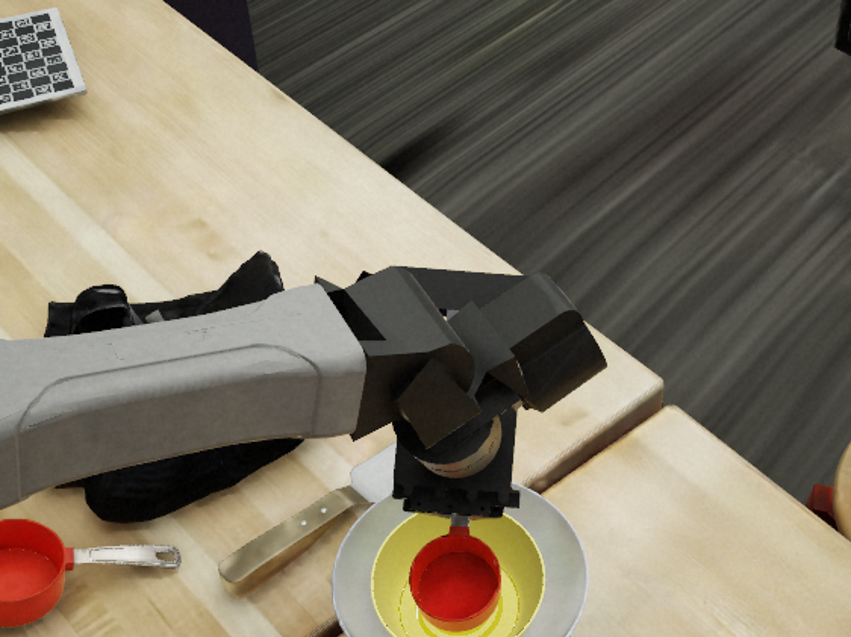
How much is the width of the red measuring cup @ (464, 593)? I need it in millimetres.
62
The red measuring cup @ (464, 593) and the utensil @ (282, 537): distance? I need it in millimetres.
160
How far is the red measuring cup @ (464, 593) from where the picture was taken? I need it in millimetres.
878
